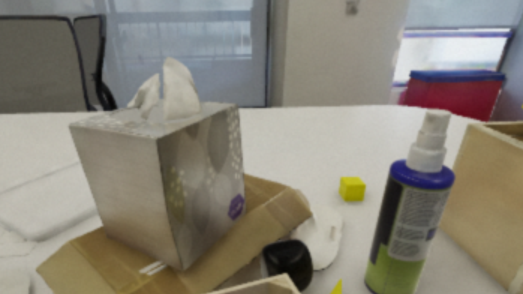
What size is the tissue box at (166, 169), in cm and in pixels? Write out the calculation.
True size ~ 17.2 cm
Opposite edges: (99, 215), (239, 120)
Size in pixels = sqrt((239 - 99)**2 + (215 - 120)**2) = 169 px
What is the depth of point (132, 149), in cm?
25.0
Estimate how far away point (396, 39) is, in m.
1.93
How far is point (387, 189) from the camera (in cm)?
28.7
